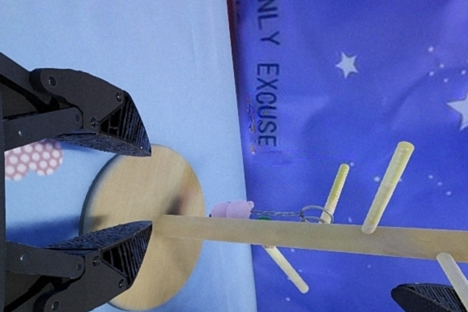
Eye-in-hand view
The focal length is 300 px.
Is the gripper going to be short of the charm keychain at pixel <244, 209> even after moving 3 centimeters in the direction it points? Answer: Yes
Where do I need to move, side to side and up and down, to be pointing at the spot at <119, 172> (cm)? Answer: Left 3.0 centimeters, up 1.2 centimeters
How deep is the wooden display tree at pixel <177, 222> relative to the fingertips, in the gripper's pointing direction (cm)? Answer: Approximately 4.9 centimeters
